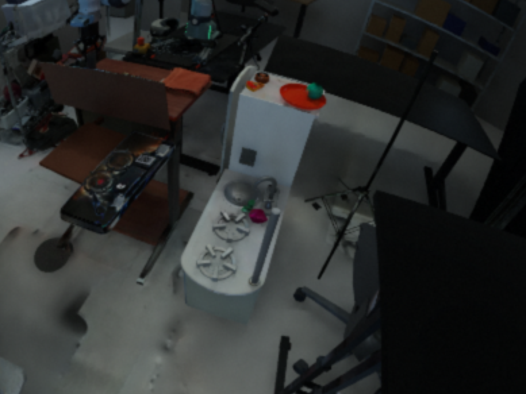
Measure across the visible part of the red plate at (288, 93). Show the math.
True span ≈ 18.2 cm
Edges: (279, 89), (324, 104)
Apparent span = √((324 - 279)² + (104 - 89)²) = 47 px
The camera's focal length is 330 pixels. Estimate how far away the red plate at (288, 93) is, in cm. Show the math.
Distance from the camera = focal length × true span / apparent span = 330 × 18.2 / 47 = 127.8 cm
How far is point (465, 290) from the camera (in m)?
0.51
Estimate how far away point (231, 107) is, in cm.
120.9
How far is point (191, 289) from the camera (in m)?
1.27
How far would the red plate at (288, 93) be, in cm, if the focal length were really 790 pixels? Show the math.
Distance from the camera = focal length × true span / apparent span = 790 × 18.2 / 47 = 305.9 cm
